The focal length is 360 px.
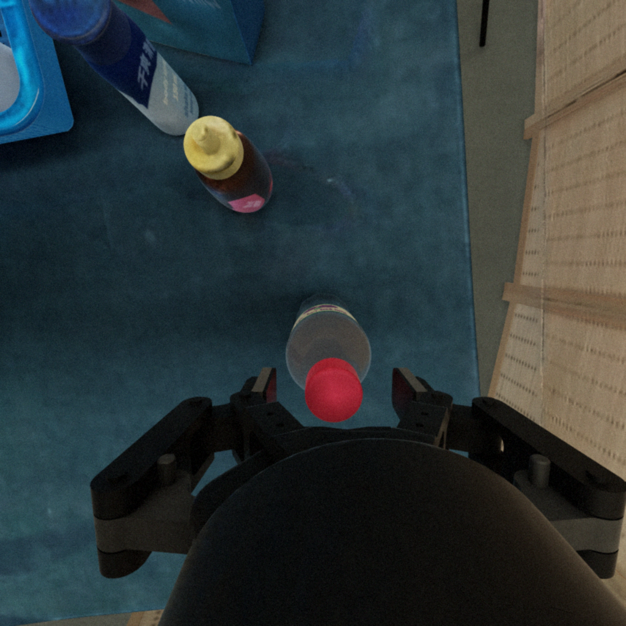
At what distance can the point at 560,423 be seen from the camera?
83.1 centimetres

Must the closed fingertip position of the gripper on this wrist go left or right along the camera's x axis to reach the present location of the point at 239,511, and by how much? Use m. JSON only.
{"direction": "left", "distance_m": 0.023}

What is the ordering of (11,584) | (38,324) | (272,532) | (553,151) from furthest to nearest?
(553,151)
(11,584)
(38,324)
(272,532)

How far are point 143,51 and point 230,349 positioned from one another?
28.9 cm

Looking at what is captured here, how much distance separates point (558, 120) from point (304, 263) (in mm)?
933

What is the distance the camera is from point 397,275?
41.1cm

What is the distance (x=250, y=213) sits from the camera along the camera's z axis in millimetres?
401

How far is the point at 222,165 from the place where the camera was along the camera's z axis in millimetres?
255

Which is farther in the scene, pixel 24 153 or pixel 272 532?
pixel 24 153

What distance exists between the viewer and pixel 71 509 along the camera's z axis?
18.14 inches

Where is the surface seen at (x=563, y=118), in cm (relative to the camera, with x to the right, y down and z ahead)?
(63.5, -49.4, 90.1)

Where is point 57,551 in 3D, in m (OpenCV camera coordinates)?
(-0.338, 0.315, 0.471)

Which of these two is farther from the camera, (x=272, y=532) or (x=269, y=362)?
(x=269, y=362)

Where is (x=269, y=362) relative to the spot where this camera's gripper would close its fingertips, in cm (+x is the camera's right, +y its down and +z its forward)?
(-6.4, 2.0, 23.9)

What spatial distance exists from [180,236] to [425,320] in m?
0.300

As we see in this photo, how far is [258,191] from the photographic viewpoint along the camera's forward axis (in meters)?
0.325

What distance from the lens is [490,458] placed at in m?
0.135

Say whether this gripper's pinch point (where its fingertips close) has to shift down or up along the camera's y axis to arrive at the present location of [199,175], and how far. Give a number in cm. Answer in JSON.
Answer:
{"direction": "up", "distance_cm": 14.9}

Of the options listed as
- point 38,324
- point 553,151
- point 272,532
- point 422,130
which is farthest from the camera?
point 553,151

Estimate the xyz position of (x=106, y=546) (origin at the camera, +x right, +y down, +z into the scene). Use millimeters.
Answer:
(-52, 58, 89)

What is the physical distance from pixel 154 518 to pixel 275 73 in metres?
0.421

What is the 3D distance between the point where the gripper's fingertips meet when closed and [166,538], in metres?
0.113

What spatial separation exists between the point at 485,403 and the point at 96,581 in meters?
0.592

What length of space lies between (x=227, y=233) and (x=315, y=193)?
0.109 m

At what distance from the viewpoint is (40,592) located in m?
0.481

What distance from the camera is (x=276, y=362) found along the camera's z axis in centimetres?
42.8

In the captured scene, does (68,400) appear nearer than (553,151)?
Yes
